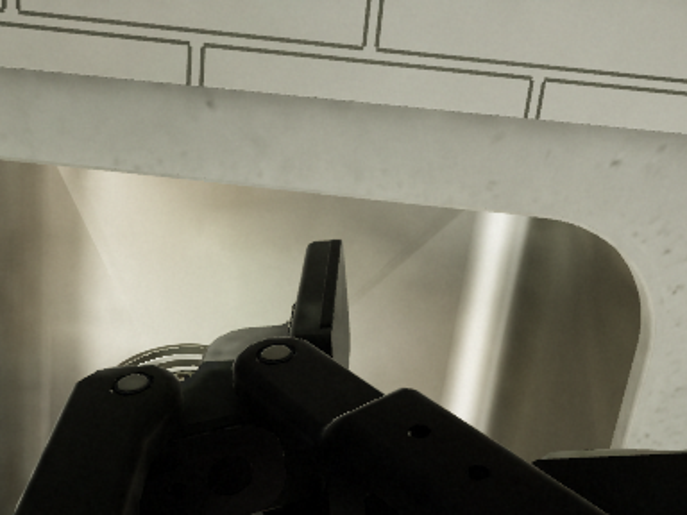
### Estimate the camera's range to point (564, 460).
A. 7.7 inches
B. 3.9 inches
B

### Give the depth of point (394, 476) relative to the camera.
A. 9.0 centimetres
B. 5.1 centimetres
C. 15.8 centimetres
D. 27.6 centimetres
A

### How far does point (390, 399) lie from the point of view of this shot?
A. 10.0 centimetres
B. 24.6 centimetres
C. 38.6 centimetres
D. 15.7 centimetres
A

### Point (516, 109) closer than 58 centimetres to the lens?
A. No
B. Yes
B

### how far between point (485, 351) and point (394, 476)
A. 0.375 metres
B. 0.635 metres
A

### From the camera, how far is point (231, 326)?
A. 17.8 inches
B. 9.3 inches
A

